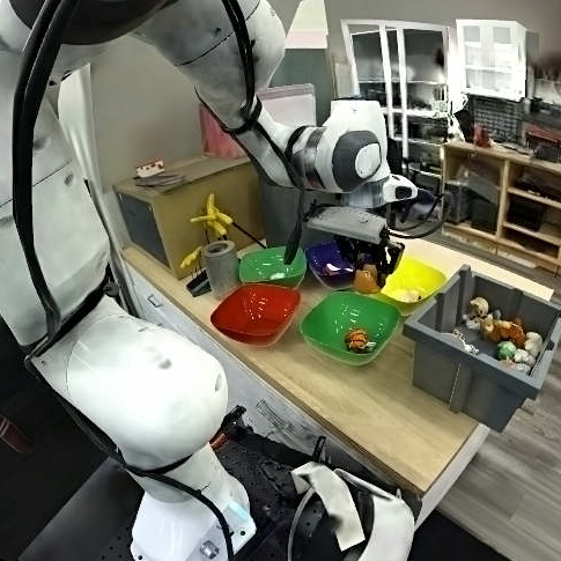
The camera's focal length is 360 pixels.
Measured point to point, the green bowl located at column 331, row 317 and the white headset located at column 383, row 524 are 53.1 centimetres apart.
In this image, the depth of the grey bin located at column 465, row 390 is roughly 56.6 centimetres.
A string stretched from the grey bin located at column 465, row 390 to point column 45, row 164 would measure 67.2 centimetres.
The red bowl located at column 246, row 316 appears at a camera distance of 96.2 centimetres.
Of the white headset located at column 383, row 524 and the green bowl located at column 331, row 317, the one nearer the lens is the white headset.
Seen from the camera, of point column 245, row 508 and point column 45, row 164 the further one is point column 245, row 508.
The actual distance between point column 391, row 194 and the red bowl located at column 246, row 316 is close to 54.2 centimetres.
